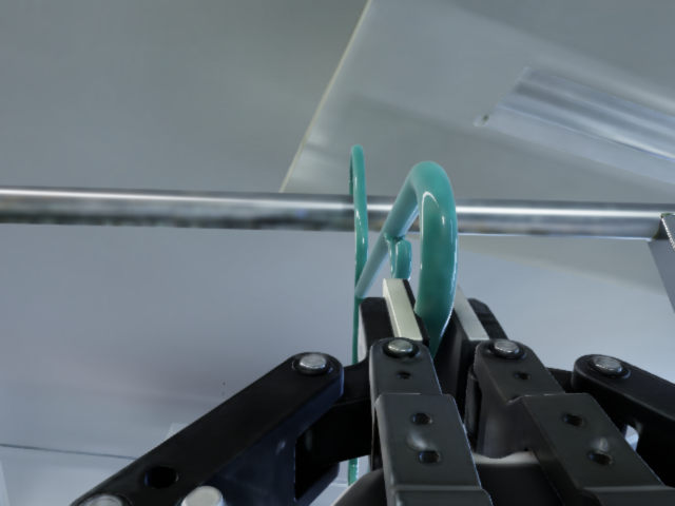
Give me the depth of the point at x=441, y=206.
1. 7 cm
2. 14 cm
2. 14 cm
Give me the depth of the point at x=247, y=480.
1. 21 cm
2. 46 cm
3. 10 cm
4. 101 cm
3. 10 cm
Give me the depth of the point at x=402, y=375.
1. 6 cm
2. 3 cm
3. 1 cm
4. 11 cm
4. 11 cm
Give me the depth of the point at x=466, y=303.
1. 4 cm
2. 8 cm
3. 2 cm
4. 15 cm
4. 15 cm
